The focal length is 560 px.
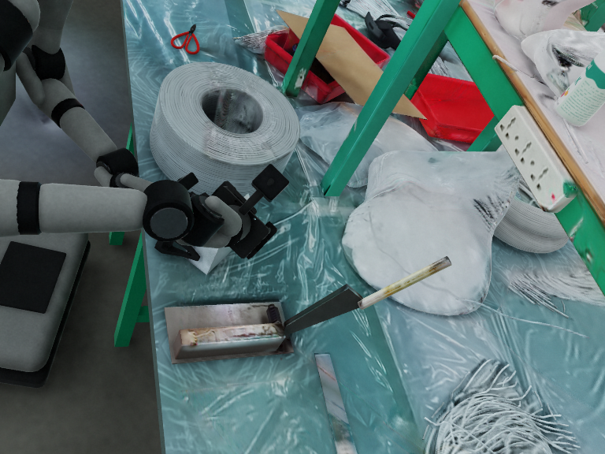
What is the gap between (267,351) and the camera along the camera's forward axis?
1.01 meters

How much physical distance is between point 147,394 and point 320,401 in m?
0.83

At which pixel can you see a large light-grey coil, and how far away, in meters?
(283, 128), 1.219 meters

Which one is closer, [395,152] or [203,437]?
[203,437]

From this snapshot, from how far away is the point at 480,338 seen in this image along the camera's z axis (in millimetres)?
1237

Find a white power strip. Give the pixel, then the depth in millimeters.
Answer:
(520, 135), 816 millimeters

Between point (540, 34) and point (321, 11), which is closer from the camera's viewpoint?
point (540, 34)

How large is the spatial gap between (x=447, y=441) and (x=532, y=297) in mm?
536

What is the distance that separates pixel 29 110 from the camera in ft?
7.03

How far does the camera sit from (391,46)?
6.251 feet

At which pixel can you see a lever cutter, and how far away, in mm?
[191, 334], 921 mm

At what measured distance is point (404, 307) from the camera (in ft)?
3.98

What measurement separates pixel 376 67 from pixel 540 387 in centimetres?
98.7

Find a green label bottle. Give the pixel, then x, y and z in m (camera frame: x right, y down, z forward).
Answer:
[592, 90], at (0.396, -0.187, 0.766)

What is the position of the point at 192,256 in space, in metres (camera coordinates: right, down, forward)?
(-0.206, 0.055, 1.050)

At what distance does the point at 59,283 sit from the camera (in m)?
1.54

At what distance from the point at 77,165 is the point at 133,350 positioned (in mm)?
769

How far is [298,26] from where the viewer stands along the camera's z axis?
161.0 centimetres

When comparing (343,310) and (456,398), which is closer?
(343,310)

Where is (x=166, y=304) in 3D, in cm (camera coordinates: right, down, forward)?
(-24.3, 13.9, 100.5)

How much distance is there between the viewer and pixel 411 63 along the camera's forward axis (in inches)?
42.18

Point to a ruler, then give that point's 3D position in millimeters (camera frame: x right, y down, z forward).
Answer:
[330, 389], at (51, 295, 1017)
